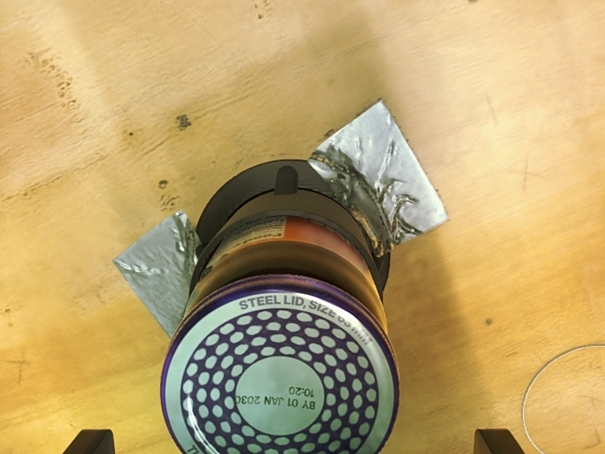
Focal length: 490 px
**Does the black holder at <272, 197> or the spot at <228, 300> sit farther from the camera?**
The black holder at <272, 197>.

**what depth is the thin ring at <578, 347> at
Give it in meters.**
Approximately 0.276 m.

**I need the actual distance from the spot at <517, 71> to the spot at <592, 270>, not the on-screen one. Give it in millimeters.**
Approximately 115 mm.

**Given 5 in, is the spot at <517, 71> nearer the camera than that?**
No.

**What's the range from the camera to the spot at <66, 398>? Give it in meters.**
Approximately 0.284 m.

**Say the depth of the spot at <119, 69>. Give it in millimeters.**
Approximately 242 mm.

